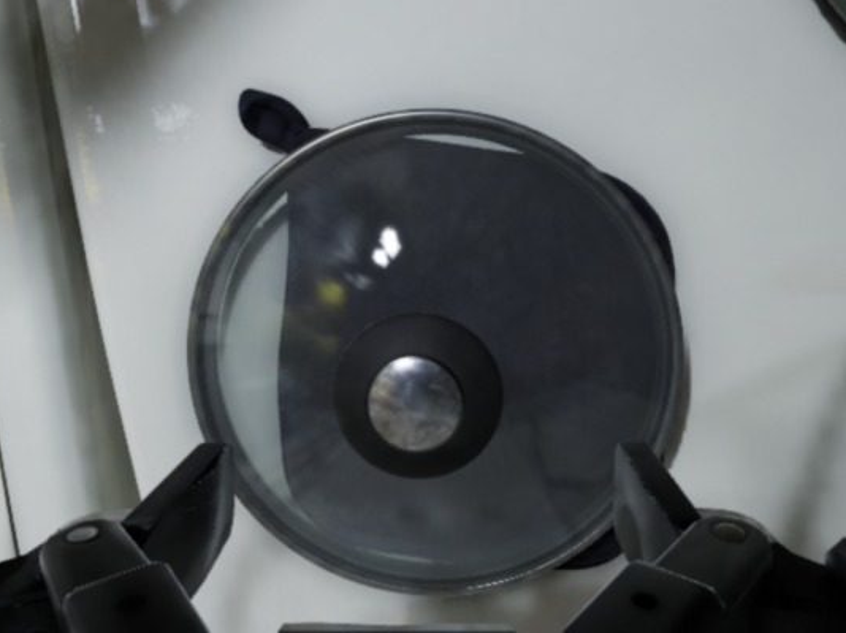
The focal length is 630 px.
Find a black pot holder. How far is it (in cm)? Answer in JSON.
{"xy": [284, 117], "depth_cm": 24.4}
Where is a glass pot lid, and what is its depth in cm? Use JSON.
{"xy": [390, 341], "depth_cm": 19.4}
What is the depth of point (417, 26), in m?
0.253
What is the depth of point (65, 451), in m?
0.245
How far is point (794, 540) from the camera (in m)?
0.282
